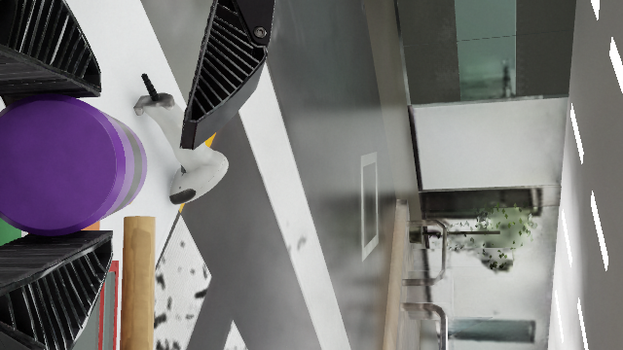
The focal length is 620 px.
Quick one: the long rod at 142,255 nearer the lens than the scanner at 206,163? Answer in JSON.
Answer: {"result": true}
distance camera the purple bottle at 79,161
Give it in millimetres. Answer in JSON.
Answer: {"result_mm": 172}
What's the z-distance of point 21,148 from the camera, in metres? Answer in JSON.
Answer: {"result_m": 0.169}
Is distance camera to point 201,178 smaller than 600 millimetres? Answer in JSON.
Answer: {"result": false}
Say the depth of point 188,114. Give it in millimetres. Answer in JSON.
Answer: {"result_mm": 228}
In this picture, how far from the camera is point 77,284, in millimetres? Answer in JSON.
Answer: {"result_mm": 166}
